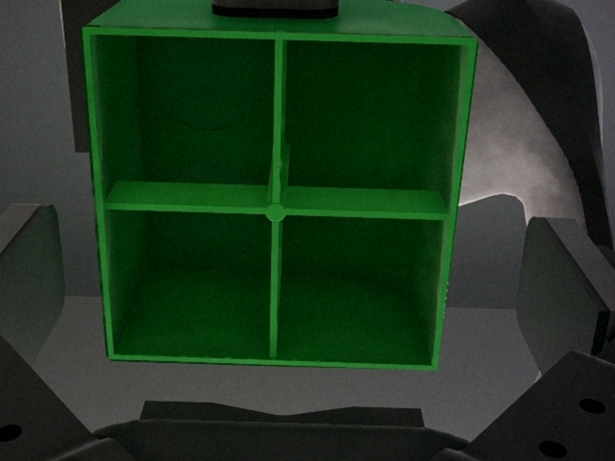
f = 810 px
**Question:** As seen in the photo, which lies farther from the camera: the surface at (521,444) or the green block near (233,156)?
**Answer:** The green block near (233,156).

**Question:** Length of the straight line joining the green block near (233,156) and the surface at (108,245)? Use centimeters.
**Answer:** ~4.0 cm.

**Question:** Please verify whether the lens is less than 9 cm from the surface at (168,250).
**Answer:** Nope.

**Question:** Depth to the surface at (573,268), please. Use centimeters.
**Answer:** ~12.3 cm.

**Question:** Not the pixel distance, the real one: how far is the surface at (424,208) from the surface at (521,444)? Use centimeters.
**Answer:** ~7.3 cm.

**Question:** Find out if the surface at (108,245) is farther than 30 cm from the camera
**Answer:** Nope.

